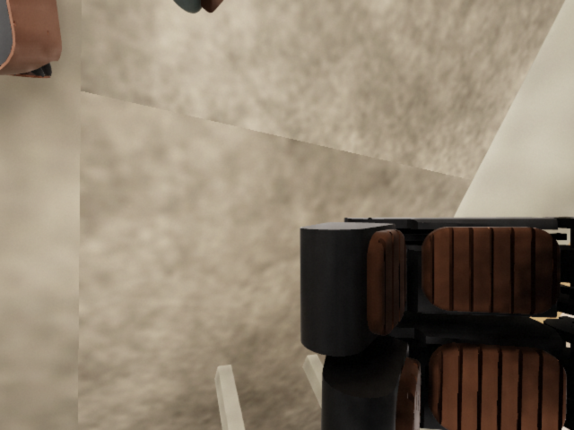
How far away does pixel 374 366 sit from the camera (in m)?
0.05

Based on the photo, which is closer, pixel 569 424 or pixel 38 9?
pixel 569 424

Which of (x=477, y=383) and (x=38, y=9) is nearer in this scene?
(x=477, y=383)

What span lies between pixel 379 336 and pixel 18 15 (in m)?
0.63

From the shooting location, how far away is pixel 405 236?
69mm

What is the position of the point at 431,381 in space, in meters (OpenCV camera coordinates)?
(0.030, 0.034, 0.060)

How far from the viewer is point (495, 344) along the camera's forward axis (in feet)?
0.20

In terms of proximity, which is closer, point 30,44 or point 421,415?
point 421,415

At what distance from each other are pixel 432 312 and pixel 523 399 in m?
0.02

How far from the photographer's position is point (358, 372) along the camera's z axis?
47 millimetres

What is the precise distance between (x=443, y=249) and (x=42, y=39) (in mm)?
707

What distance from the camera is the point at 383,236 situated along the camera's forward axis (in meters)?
0.05

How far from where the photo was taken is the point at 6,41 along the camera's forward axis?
41.3 cm

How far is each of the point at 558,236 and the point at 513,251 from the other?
0.02 m

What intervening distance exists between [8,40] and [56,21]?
20.6cm

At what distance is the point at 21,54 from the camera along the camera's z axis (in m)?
0.44

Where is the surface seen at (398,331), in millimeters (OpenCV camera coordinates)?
(25, 26, 65)

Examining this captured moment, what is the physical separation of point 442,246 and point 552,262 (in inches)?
0.84

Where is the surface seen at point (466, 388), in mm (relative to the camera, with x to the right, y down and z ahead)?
(36, 35, 59)

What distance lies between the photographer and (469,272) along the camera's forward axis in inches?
2.40

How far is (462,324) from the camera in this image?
6.7 centimetres
